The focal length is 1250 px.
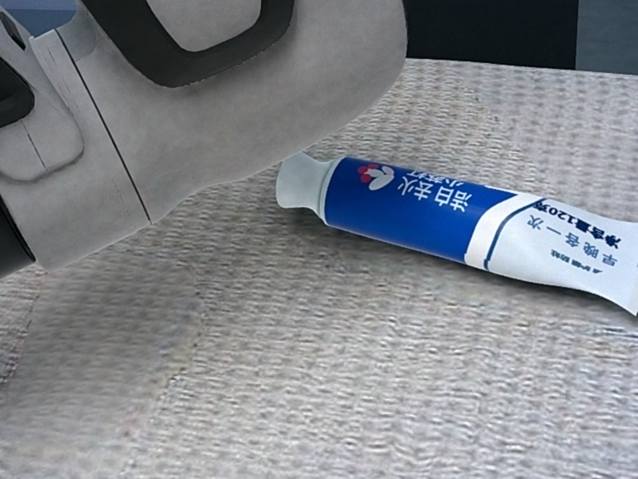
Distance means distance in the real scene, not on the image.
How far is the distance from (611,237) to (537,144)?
105 mm

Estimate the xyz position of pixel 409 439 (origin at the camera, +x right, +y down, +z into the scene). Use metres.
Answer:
(0.038, 0.085, 0.535)

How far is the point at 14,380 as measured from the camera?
582 millimetres

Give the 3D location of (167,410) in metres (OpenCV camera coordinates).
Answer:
(-0.067, 0.076, 0.557)

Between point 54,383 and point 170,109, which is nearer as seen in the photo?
point 170,109

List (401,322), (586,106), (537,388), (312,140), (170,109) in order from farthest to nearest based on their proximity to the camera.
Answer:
(586,106)
(401,322)
(537,388)
(312,140)
(170,109)

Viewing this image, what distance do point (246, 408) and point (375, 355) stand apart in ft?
0.212

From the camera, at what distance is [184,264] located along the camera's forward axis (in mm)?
629

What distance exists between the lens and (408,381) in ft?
1.836

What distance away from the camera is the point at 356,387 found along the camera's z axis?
1.836 feet

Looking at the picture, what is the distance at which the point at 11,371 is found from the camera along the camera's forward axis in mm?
586

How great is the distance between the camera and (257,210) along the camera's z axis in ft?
2.153

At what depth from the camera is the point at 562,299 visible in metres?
0.589

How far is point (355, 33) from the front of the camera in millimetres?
490

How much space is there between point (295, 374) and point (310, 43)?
6.34 inches

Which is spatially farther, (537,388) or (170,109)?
(537,388)

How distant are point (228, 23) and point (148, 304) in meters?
0.201

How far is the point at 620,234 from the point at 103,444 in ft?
0.841

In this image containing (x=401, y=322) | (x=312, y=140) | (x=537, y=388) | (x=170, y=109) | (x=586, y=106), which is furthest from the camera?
(x=586, y=106)

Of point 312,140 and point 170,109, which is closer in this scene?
point 170,109

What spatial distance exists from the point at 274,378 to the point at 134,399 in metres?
0.063

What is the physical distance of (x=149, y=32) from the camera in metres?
0.441

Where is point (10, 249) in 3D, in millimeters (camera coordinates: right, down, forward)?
(-119, 4, 484)
